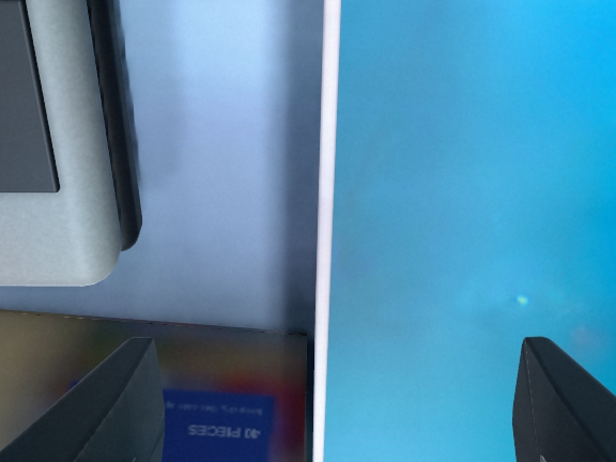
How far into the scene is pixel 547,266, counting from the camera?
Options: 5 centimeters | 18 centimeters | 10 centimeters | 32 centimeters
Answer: 32 centimeters
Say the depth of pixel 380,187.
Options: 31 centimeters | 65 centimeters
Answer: 31 centimeters
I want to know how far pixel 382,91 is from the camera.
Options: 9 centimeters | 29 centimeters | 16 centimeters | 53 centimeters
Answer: 29 centimeters
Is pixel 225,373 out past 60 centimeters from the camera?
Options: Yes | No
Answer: Yes
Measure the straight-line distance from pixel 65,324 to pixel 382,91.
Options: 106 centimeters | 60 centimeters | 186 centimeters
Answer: 106 centimeters
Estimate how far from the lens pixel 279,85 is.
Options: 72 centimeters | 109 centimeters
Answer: 109 centimeters
